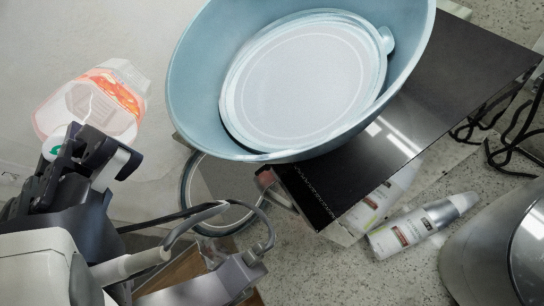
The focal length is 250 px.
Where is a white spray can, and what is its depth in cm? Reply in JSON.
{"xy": [383, 238], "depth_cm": 46.5}
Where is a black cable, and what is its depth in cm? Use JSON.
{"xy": [536, 103], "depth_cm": 35.7}
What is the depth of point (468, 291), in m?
0.326
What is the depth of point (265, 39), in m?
0.388
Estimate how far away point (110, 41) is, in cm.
49.9
